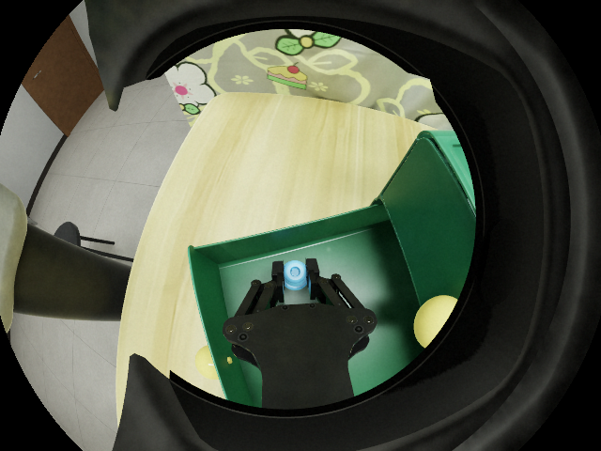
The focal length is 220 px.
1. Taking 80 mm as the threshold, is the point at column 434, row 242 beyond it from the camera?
yep
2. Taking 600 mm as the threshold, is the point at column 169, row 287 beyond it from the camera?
nope
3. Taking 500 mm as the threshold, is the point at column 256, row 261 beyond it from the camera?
nope
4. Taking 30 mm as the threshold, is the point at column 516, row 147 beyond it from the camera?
nope
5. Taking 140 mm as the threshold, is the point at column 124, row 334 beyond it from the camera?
yep
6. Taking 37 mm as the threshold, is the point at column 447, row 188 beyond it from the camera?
yep
